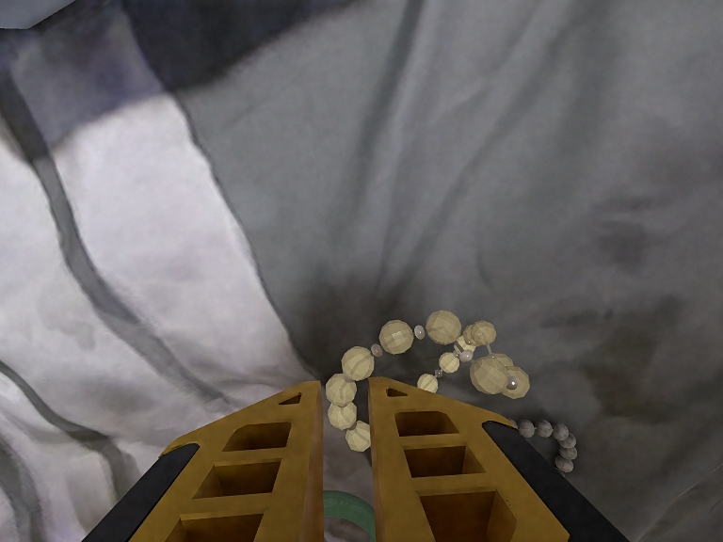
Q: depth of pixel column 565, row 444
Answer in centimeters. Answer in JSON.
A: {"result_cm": 17.4}
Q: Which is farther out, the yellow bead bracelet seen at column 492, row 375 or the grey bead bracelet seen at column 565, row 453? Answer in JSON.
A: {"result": "grey bead bracelet"}
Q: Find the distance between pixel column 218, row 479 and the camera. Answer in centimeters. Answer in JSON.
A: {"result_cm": 5.6}
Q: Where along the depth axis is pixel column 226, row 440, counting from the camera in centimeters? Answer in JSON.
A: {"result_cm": 6.1}
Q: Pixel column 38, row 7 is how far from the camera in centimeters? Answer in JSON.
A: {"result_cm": 10.8}
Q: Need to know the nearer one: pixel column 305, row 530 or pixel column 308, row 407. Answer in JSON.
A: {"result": "pixel column 305, row 530"}
